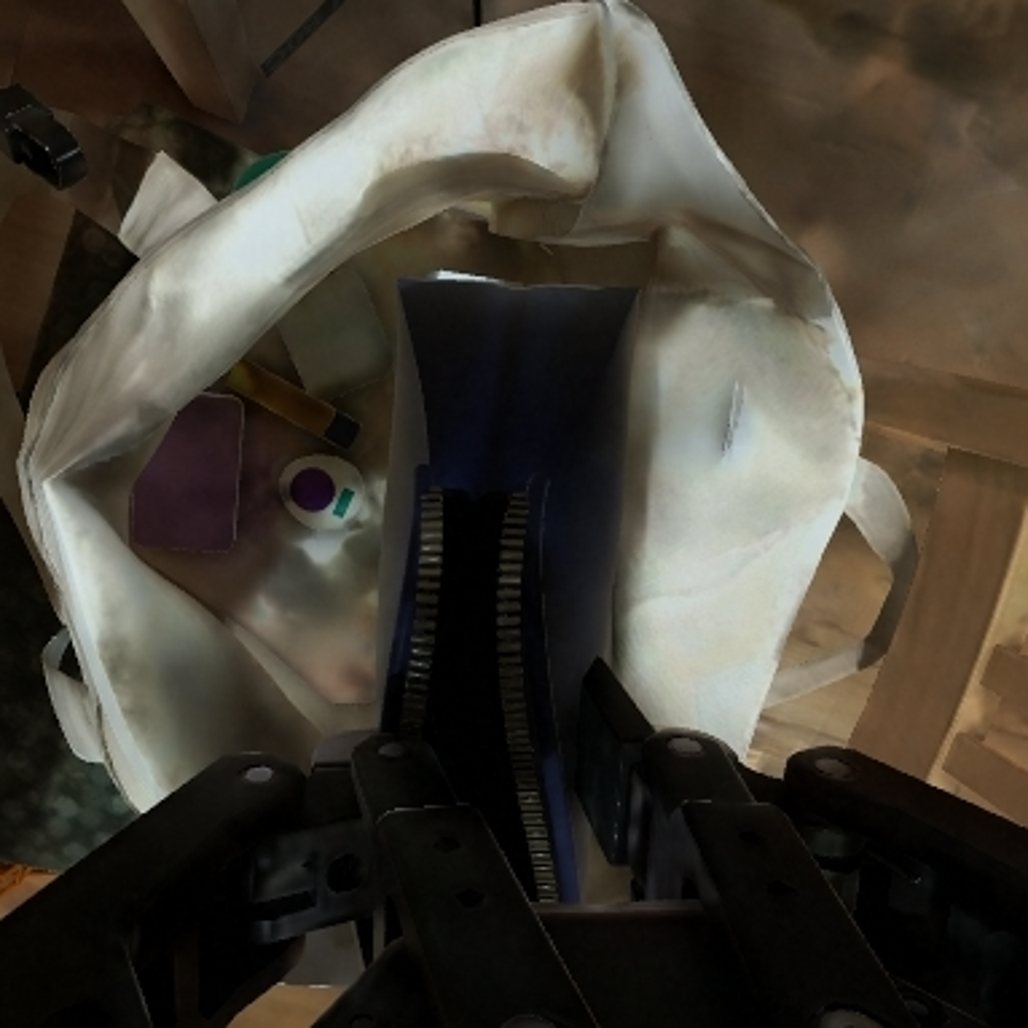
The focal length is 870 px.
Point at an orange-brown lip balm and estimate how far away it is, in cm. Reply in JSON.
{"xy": [259, 387], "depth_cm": 41.7}
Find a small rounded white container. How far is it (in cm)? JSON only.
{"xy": [312, 481], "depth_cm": 42.7}
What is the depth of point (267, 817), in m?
0.107
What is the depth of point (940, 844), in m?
0.103
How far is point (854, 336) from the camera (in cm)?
93.6
